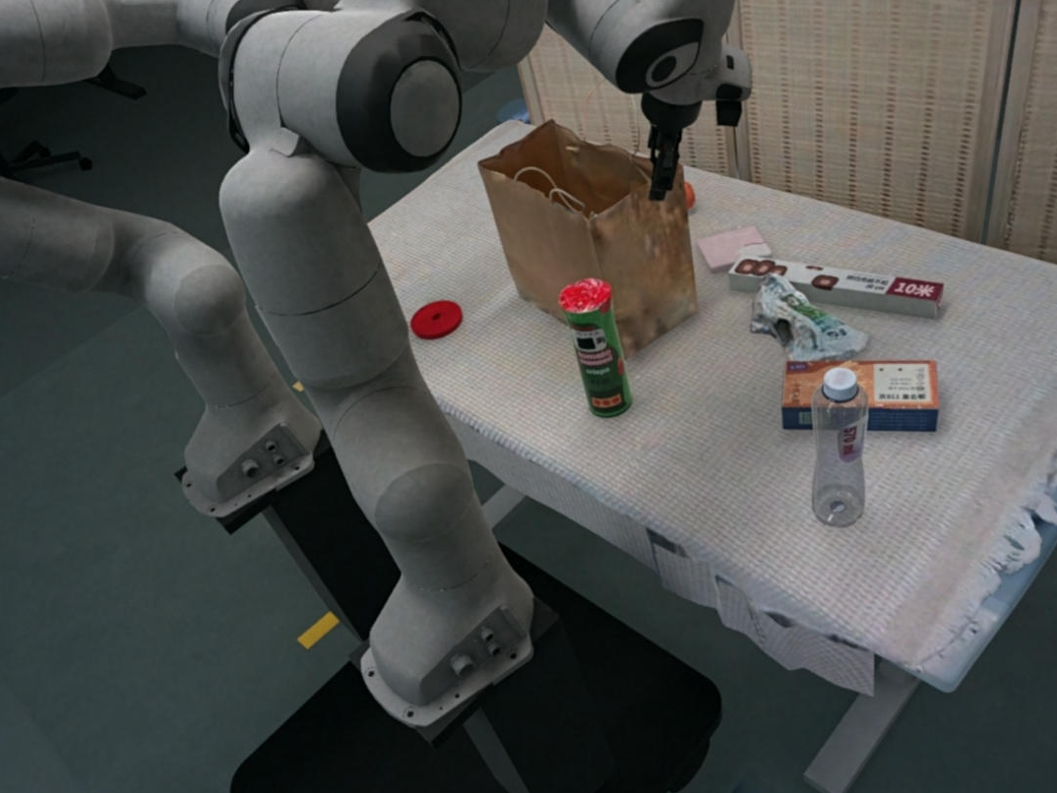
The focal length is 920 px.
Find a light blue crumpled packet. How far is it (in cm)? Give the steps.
Pixel: (837, 338)
Edges: (786, 354), (818, 308)
Size in pixels = sqrt((818 - 786)^2 + (354 - 308)^2) = 56 px
True size: about 8.8 cm
Distance = focal length * true size / size in pixels = 920 * 8.8 / 56 = 144.6 cm
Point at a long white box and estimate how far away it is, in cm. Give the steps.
Pixel: (915, 300)
Edges: (728, 271), (941, 301)
Size in pixels = sqrt((941 - 728)^2 + (301 - 271)^2) = 215 px
True size: about 32.4 cm
Distance = focal length * true size / size in pixels = 920 * 32.4 / 215 = 138.6 cm
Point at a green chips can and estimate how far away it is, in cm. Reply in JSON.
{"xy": [600, 329], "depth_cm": 122.7}
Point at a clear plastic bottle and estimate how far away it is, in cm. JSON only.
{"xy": [833, 434], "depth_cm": 101.6}
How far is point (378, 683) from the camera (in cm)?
108.1
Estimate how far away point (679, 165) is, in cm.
130.8
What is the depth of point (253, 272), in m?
0.707
